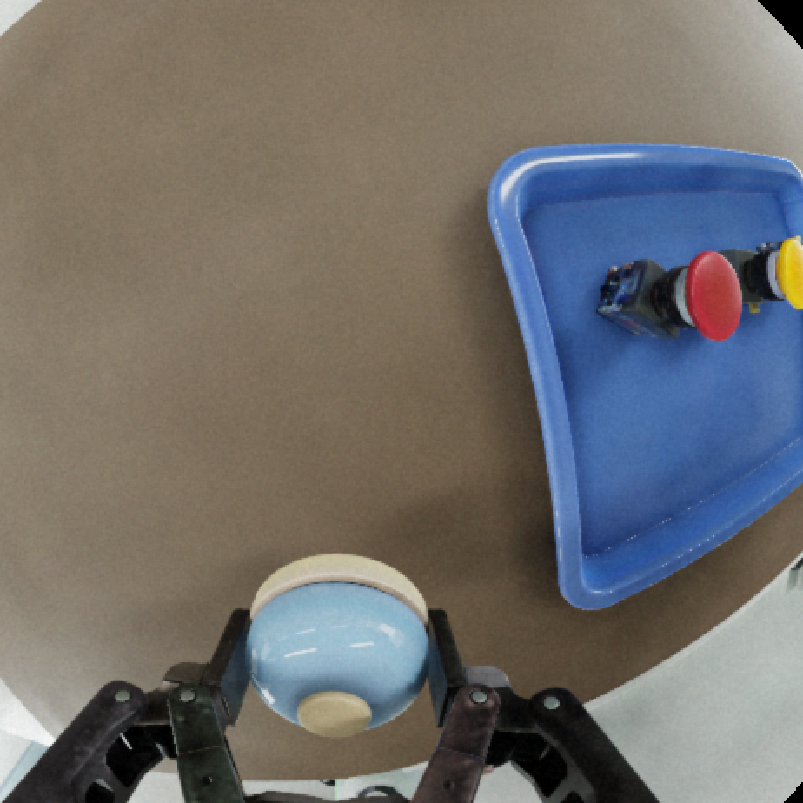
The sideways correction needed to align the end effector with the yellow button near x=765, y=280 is 9 inches right.
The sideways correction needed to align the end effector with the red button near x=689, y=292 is 5 inches right.
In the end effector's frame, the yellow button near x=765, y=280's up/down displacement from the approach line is 6 inches up.
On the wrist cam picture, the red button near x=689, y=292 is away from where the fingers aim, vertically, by 5 inches up.
